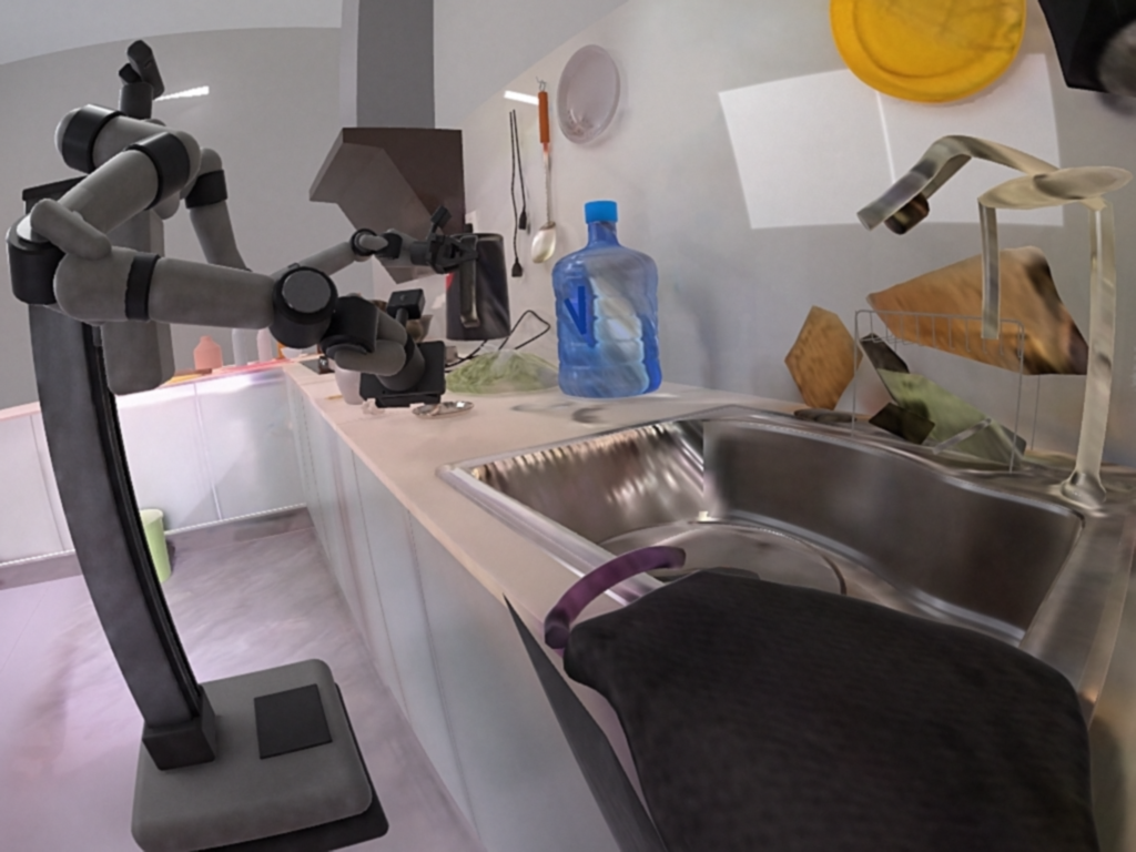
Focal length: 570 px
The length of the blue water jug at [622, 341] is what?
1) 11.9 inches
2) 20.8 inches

1)

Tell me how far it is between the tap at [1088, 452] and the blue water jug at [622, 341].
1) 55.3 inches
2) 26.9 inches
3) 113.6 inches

2)

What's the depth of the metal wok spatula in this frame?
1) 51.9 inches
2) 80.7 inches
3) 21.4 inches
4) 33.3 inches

1)

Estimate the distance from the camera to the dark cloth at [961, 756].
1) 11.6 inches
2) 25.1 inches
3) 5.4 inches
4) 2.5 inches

3)

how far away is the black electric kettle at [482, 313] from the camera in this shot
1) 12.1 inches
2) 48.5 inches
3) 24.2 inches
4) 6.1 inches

2)

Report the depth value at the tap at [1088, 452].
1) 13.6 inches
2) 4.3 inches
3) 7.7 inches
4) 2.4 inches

1)

